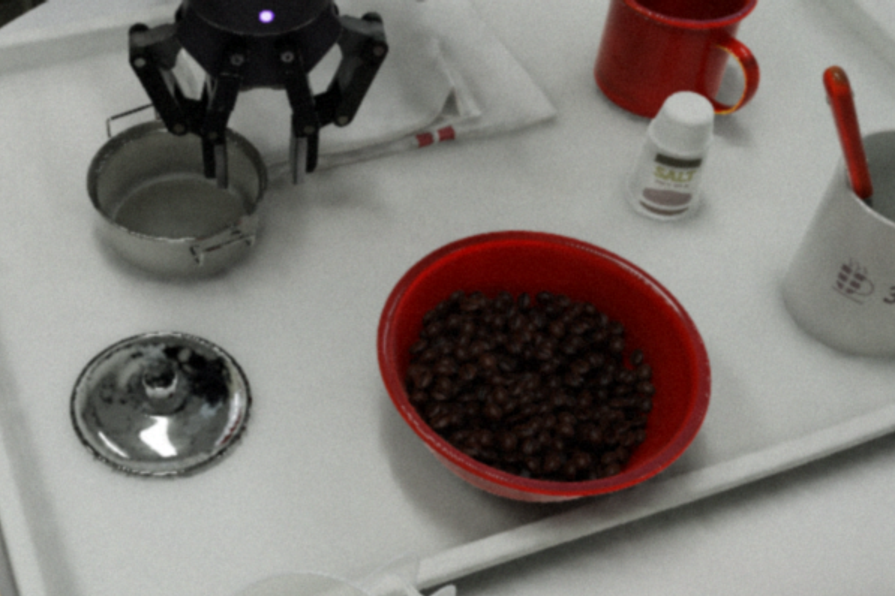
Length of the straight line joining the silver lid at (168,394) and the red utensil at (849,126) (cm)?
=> 35.5 cm
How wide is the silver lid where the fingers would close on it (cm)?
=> 9.3 cm
